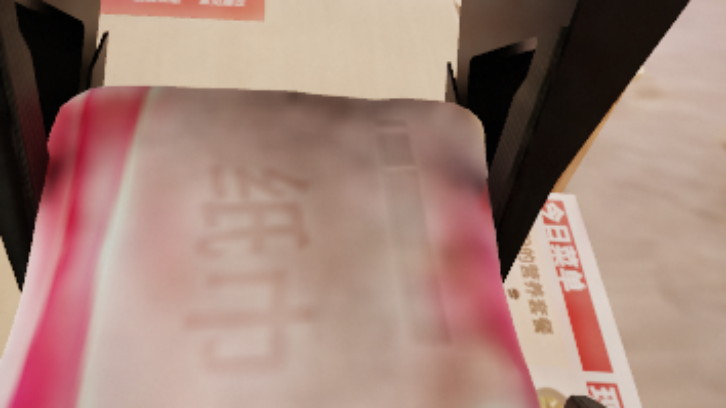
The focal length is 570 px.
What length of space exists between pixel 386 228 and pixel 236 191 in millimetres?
26

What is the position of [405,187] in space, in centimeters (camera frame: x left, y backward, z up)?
(-0.7, -10.1, 0.3)

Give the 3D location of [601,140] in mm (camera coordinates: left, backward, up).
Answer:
(-633, -1586, 174)

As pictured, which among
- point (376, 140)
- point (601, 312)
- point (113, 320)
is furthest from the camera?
point (601, 312)

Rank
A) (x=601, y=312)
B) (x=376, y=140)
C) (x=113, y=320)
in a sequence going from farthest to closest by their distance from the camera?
1. (x=601, y=312)
2. (x=376, y=140)
3. (x=113, y=320)

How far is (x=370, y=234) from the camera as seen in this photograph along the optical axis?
0.308ft

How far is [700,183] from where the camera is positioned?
1544mm

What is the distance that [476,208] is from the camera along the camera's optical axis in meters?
0.10

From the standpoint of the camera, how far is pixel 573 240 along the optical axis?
1.369 ft

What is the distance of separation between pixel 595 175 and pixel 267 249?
1.54 m

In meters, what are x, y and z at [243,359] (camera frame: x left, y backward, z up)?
(0.017, -0.079, -0.022)

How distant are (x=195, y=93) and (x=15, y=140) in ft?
0.11

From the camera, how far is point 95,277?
0.09m

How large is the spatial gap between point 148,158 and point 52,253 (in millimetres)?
22

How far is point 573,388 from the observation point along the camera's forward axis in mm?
353

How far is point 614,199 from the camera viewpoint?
1.47 m

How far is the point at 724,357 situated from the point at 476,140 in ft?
4.53

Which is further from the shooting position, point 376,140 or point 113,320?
point 376,140

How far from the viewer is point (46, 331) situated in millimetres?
83

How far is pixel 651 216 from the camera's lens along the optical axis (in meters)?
1.45

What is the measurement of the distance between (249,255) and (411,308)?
1.03 inches
